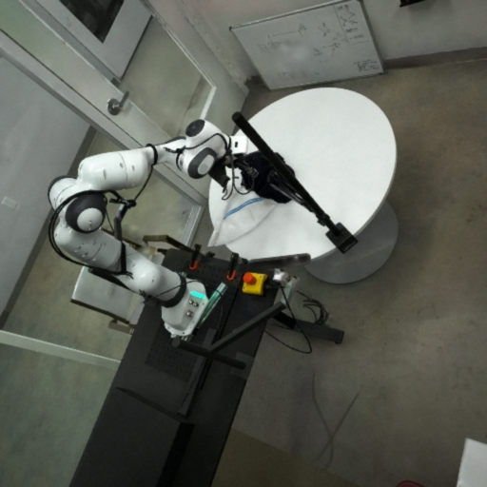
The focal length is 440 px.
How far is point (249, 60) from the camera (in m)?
3.114
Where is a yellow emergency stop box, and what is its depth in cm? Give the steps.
Position in the image: (259, 289)
Opposite edges: (257, 295), (259, 273)
Size in the image = √((259 - 257)² + (295 - 273)²) = 22 px
True size ≈ 7.9 cm
Depth = focal length × true size / size in the image = 440 × 7.9 / 22 = 158.0 cm
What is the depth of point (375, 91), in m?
2.823
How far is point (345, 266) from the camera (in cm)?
243.8
